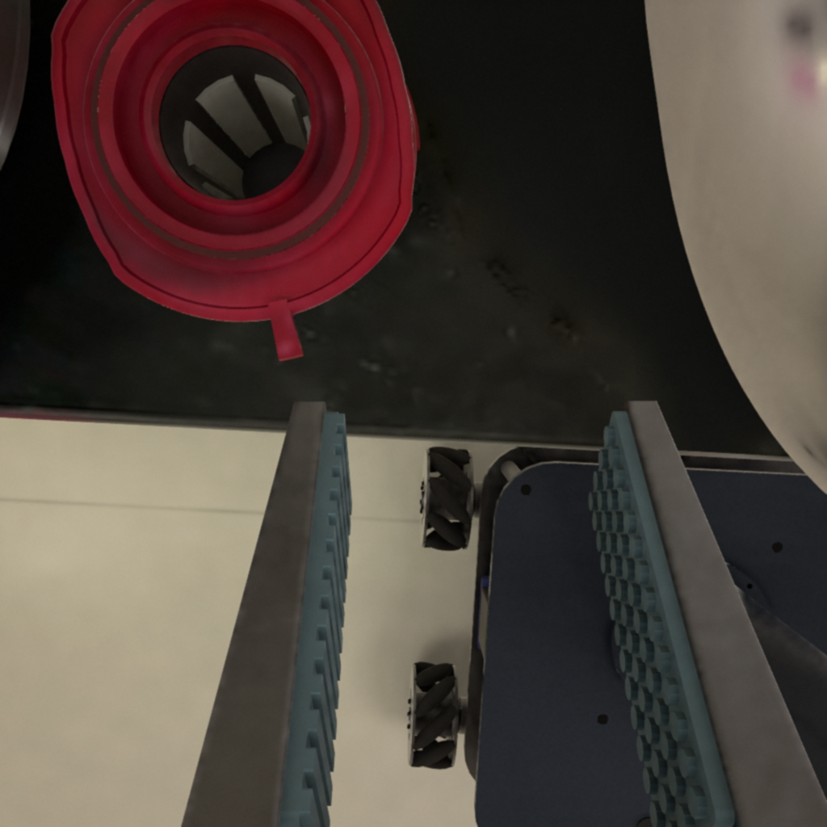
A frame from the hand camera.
### How far ahead of the fingertips is the red ring at (319,149), measured along the gripper's pointing direction? Roughly is fine.
9 cm

### How much space is there between your fingertips and the surface at (292,5)? Roughly is fine.
12 cm

### Where does the red ring at (319,149) sit laterally compared with the fingertips? Roughly is fine.
Left: 3 cm

### For this frame, decide whether the end effector is aligned with the surface at (384,46) to within 1.4 cm. Return a boolean.
False

### Checking alignment with the surface at (803,23): does the arm go left or right?
Right

### Along the approach direction, how far is the surface at (384,46) past the fingertips? Roughly is fine.
11 cm

